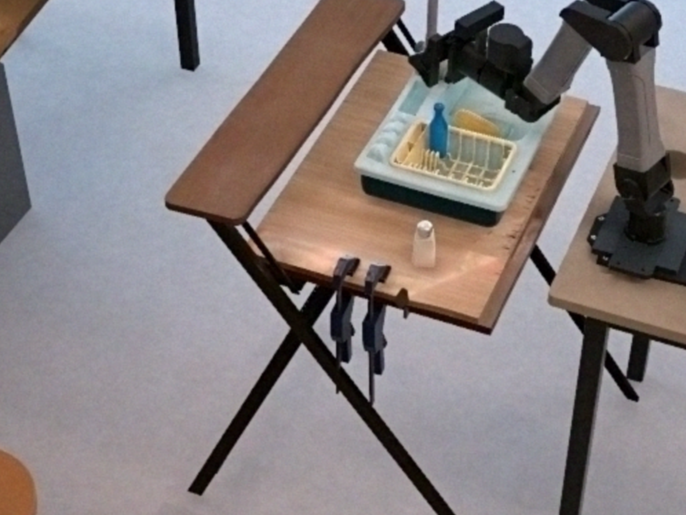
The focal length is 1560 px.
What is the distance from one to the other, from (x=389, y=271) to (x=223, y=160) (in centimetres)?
32.7

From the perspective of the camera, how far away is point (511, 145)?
8.338ft

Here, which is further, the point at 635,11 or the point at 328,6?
the point at 328,6

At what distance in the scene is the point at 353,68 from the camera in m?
2.688

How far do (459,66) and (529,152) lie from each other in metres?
0.191

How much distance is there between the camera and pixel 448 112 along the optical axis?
2.699 m

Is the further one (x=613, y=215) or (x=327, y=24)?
(x=327, y=24)

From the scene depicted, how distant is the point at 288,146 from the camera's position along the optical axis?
2.535 metres

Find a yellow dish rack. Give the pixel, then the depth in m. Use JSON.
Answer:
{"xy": [407, 148], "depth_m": 2.552}

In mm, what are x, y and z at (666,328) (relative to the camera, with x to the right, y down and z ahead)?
(499, 110, 2397)

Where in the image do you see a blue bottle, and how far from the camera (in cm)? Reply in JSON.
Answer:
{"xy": [441, 143], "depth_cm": 255.3}

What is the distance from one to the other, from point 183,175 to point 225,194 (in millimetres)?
83

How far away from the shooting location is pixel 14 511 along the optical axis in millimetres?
2501

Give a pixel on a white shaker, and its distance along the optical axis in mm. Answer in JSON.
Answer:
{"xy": [422, 241], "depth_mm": 2430}

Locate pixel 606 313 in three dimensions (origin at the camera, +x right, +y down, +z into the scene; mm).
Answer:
(412, 87, 2426)

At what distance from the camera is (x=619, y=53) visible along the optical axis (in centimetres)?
229.1

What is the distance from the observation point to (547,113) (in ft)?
8.567

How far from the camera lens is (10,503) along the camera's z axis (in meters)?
2.513

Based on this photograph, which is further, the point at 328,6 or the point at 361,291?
the point at 328,6

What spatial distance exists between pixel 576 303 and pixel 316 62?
2.097 feet
